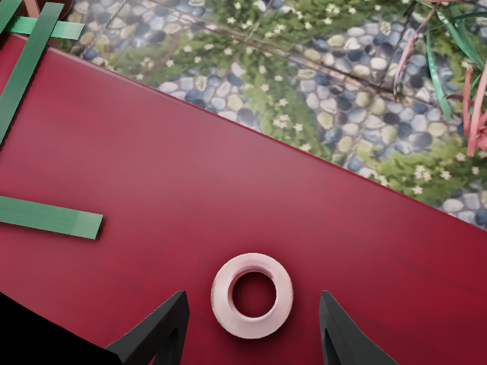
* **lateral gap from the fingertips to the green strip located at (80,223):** 4 inches to the left
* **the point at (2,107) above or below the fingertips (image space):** Above
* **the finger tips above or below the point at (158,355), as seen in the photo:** Above
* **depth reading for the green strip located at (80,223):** 7 inches
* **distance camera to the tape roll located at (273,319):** 6 inches
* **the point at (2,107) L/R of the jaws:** Left
